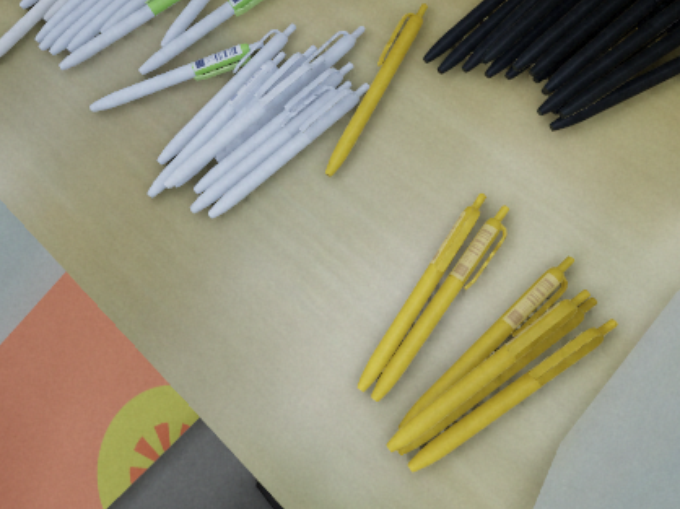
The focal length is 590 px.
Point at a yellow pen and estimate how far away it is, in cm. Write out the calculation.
Location: (449, 397)
Edges: (388, 448), (588, 291)
Apparent span = sqrt((588 - 388)^2 + (448 - 291)^2) = 254 px
Actual span ≈ 14.5 cm
Distance = focal length * actual span / apparent span = 590 * 14.5 / 254 = 33.7 cm
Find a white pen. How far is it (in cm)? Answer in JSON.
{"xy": [34, 18], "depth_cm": 50.0}
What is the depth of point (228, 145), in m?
0.420
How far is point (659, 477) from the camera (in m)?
0.171
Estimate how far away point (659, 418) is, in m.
0.203
